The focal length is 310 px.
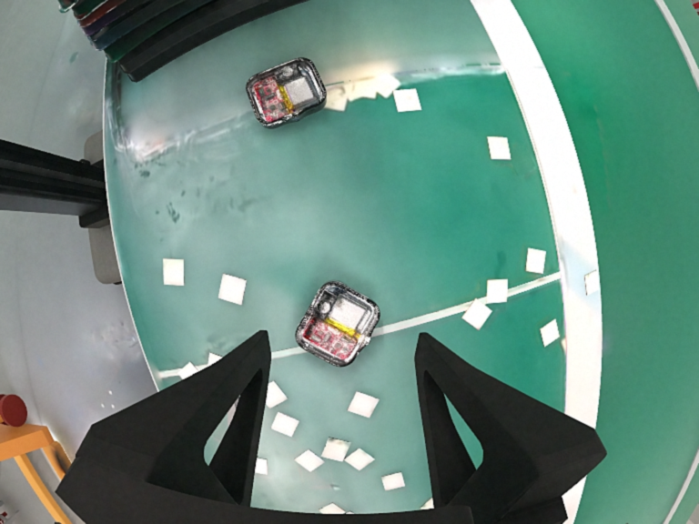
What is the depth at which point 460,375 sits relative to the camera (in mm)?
75

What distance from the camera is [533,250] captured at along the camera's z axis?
182 millimetres

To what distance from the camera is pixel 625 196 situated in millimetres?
186

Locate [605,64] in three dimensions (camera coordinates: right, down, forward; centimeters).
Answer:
(24.0, -18.6, 17.8)

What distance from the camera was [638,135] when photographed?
0.600 feet

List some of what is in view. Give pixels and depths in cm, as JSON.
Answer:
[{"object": "white paper square", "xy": [355, 458], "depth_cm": 18.7}, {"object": "black watch case", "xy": [338, 313], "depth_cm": 17.6}]

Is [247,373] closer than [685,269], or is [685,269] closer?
[247,373]

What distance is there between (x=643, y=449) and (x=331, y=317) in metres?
0.426

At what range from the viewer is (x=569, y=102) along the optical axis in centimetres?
17.9

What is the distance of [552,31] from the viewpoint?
0.573 feet

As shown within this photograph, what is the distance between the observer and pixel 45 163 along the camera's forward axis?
0.388m

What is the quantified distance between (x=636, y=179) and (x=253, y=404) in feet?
1.066

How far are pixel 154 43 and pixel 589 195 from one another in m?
0.331

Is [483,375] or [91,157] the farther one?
[91,157]

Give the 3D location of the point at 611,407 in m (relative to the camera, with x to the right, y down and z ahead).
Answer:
(0.249, 0.138, 0.199)

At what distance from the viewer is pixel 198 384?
0.065 m

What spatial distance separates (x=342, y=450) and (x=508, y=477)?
0.559ft

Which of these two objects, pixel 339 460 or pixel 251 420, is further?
pixel 339 460
